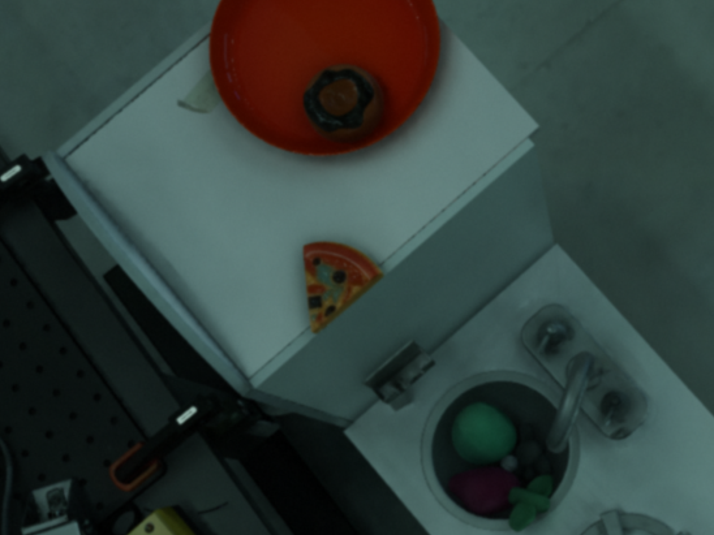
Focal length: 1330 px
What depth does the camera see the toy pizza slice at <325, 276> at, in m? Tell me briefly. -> Roughly 1.02 m from the viewpoint.
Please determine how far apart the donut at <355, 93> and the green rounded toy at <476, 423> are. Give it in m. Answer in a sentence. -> My estimate is 0.46 m.
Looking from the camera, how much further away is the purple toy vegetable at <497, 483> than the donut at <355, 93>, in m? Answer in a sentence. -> The purple toy vegetable at <497, 483> is farther by 0.31 m.
